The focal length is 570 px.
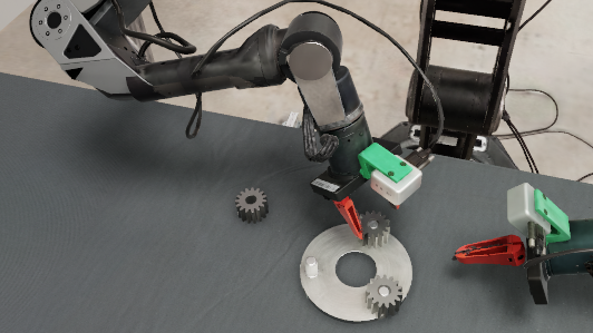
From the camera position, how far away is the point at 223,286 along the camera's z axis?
0.700 meters

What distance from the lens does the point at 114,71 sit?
0.612 m

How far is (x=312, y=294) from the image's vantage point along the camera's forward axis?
676 millimetres

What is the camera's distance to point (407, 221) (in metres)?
0.746

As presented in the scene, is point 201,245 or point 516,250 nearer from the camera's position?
point 516,250

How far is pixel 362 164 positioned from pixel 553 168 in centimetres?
155.1

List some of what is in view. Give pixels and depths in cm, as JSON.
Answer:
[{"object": "silver carrier plate", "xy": [327, 296], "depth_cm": 67.2}, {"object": "gear", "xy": [248, 208], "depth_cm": 74.5}]

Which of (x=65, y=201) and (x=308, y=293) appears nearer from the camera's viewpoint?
(x=308, y=293)

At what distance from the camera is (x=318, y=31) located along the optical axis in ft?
1.821

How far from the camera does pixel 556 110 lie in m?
2.118

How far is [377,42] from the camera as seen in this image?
2.477 metres

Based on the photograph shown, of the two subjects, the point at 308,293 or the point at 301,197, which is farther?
the point at 301,197

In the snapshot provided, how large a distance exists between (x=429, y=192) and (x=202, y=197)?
1.036 ft

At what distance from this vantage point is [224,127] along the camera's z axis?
88.7cm

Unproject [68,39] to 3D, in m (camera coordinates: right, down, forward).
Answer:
(-0.245, -0.137, 0.618)

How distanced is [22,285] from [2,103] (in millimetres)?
379

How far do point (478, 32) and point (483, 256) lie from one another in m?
0.501

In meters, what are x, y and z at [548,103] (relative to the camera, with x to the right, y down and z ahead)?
(0.978, -0.246, 2.157)
